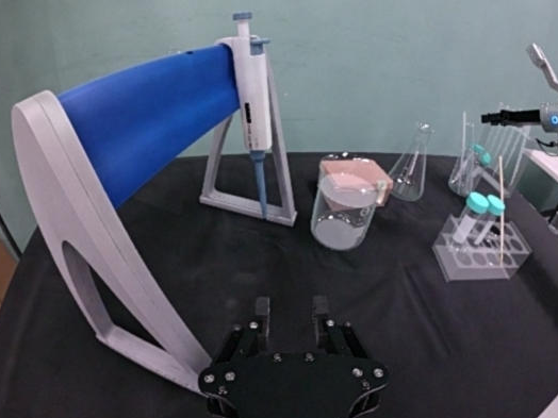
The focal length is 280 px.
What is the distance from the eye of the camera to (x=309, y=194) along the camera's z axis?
51.0cm

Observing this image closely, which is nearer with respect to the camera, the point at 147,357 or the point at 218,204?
the point at 147,357

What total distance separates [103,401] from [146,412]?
5.0 centimetres

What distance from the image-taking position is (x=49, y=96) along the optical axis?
8.8cm

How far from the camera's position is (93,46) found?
1.854 ft

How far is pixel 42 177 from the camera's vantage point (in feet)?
0.313

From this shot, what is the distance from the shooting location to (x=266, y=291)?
13.34 inches

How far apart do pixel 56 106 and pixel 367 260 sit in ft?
1.301

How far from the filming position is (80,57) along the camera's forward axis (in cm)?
57.2

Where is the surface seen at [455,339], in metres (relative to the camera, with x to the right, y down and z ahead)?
(0.230, 0.169, 0.288)

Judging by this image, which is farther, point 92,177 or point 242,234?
point 242,234

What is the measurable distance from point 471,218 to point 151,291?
1.322ft

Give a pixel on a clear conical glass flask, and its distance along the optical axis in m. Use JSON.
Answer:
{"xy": [414, 176], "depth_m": 0.488}

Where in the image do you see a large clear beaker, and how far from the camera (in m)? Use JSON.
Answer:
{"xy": [360, 193], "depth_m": 0.331}

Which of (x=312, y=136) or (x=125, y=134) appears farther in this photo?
(x=312, y=136)

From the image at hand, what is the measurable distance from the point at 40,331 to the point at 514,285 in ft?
2.371

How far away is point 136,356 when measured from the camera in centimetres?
23.4

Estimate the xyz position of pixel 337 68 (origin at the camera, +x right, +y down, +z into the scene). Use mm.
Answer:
(180, -433, 782)

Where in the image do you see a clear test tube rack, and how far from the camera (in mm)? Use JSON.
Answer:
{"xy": [482, 258], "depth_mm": 396}

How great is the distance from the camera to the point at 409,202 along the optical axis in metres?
0.518
